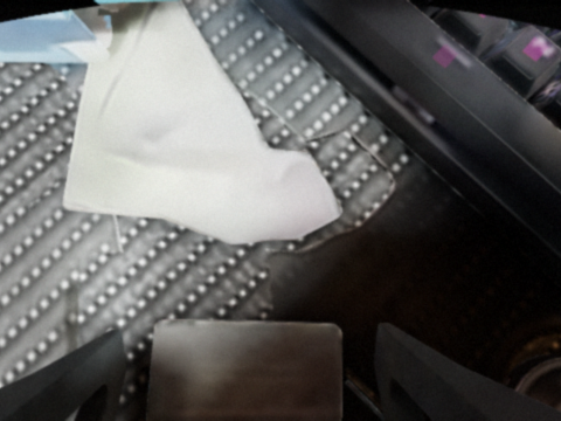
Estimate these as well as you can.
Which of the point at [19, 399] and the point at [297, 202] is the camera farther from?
point at [297, 202]

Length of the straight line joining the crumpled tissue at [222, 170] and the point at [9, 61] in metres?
0.082

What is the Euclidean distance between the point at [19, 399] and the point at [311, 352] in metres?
0.077

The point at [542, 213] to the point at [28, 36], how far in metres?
0.157

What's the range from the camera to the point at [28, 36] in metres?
0.131

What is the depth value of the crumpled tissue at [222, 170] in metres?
0.140

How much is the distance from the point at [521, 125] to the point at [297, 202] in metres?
0.065

